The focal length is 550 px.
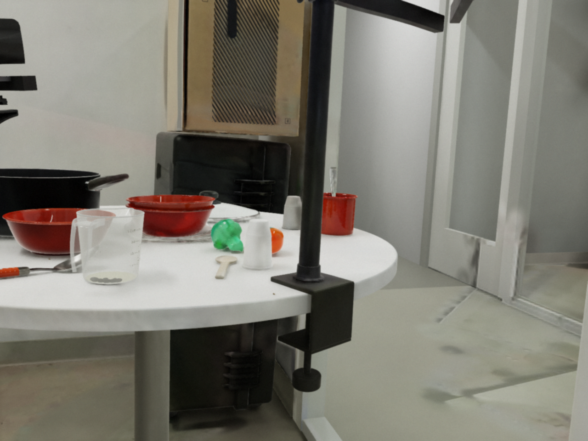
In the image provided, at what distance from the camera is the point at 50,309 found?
1.893 ft

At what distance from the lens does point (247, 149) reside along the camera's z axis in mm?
1631

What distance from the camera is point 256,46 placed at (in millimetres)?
1506

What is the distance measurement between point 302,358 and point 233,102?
820mm

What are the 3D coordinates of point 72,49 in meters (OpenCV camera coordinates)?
(-0.836, -0.644, 2.057)

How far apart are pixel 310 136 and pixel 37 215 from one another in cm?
50.1

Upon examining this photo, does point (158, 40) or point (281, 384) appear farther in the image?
point (158, 40)

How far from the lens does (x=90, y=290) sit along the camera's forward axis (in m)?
0.65

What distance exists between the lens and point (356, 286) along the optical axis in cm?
74.5

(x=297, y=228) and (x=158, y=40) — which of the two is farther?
(x=158, y=40)

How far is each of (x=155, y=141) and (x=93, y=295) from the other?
165.2 centimetres

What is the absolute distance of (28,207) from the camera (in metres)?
0.92

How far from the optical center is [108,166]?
7.078 feet

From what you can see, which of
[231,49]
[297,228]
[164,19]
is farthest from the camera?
[164,19]

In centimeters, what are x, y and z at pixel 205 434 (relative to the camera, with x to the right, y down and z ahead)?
(-27.8, 67.1, 171.2)

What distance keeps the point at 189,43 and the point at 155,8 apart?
0.80m

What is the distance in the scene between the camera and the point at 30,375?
2.07 m
